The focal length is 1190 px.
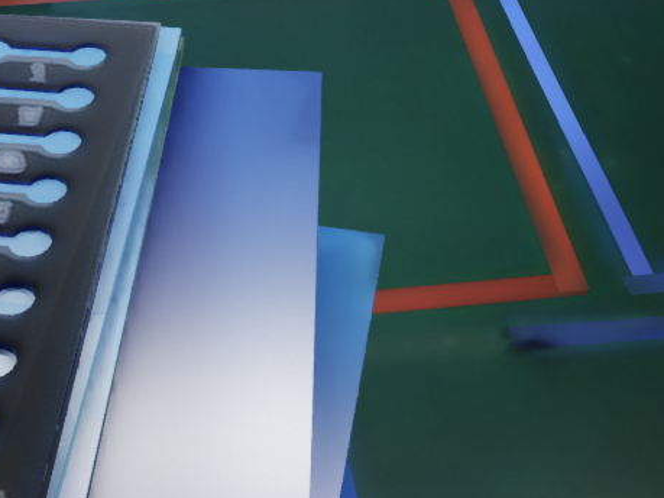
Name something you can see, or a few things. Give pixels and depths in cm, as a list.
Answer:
- blue rectangular sheet (220, 284): 34.2 cm

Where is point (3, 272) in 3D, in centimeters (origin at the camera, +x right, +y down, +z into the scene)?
(-9.1, 0.7, 32.5)

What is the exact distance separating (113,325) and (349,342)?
0.124m

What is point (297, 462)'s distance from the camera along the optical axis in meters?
0.299

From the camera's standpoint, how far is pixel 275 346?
32.6 cm

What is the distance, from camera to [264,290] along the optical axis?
0.341 m

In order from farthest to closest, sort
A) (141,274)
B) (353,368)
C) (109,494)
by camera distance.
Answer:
(353,368) > (141,274) > (109,494)

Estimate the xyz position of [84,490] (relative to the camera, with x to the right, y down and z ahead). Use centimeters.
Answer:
(-6.1, 5.9, 28.6)

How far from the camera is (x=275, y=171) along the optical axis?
0.378 metres

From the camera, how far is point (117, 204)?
1.152 feet

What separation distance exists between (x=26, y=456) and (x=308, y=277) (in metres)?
0.102

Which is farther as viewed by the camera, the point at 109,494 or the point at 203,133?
the point at 203,133

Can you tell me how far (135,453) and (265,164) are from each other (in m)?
0.118

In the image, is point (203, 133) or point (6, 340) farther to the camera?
point (203, 133)

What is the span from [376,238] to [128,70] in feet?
0.415

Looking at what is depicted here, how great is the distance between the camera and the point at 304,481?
0.968ft

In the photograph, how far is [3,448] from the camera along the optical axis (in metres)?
0.283

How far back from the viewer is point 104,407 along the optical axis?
11.98 inches
